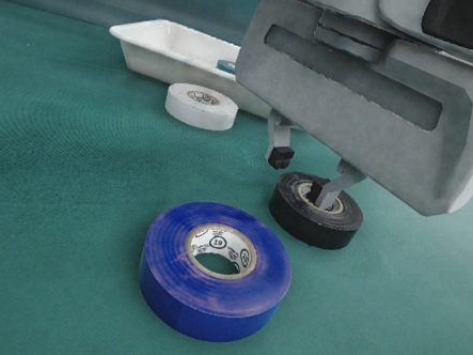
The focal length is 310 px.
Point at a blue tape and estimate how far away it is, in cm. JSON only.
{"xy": [198, 299], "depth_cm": 12.7}
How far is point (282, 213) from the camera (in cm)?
21.7
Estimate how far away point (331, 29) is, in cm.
18.6
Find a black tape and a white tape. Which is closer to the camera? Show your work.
Black tape: pixel (287, 204), depth ≈ 21.3 cm
White tape: pixel (221, 113), depth ≈ 31.2 cm
Depths: 21.3 < 31.2
Answer: black tape
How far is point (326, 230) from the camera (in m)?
0.205
